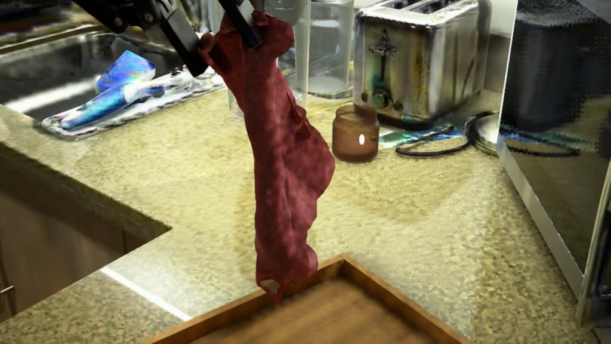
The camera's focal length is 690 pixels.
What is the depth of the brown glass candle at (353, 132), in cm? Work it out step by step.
True size ~ 6.2 cm
Edge pixels: (332, 132), (378, 134)
Size in the image = sqrt((378 - 332)**2 + (134 - 132)**2) = 46 px
Distance = focal length * true size / size in the image = 690 * 6.2 / 46 = 93.0 cm
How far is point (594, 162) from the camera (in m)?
0.595
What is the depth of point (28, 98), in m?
1.503
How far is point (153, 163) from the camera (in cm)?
92.3
